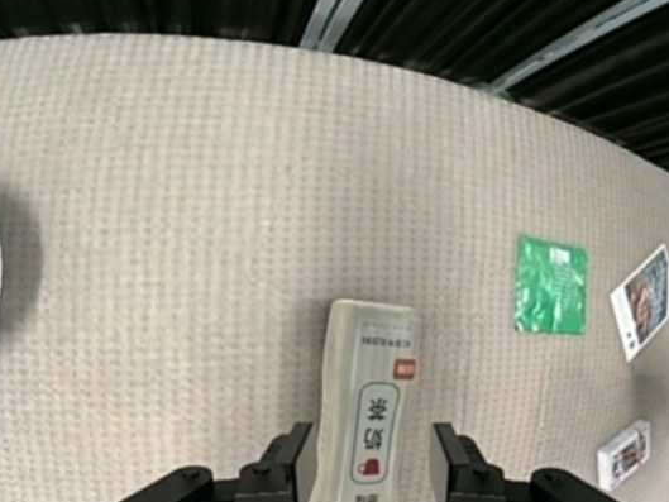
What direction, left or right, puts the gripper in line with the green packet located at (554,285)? right
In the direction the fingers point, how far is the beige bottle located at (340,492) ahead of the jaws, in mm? about 118 millimeters
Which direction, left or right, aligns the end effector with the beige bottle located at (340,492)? left
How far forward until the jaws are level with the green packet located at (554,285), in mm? about 249 millimeters
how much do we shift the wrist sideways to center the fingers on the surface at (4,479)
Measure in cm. left: 29.0 centimeters
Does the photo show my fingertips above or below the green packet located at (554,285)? below
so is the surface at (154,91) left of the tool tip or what yes
